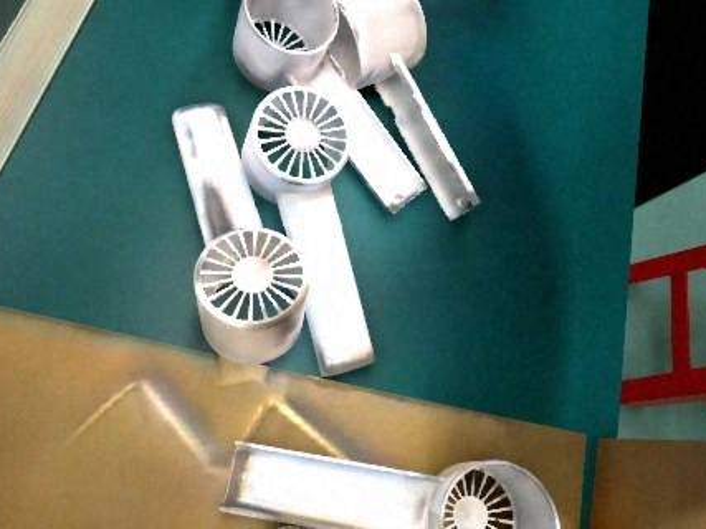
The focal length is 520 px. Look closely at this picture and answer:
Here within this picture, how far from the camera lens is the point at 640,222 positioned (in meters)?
1.328

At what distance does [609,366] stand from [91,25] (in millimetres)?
406

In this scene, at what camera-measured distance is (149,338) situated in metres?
0.289

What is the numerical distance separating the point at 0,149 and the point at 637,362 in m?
1.286

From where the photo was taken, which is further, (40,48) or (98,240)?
(40,48)

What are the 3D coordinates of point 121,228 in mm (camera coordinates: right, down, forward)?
(-134, -21, 303)

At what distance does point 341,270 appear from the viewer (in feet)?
0.992

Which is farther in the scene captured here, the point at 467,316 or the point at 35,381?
the point at 467,316

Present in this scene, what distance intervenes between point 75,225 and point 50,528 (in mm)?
156

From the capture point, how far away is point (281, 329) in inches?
10.08

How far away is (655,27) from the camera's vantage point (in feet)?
1.578

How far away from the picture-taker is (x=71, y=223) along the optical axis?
0.297 metres

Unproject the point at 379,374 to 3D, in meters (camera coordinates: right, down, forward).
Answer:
(0.016, 0.066, 0.313)

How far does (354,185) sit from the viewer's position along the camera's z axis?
13.60 inches

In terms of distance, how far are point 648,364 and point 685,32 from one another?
3.204 ft

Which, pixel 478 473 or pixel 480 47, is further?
pixel 480 47

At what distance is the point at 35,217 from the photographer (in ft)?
0.963
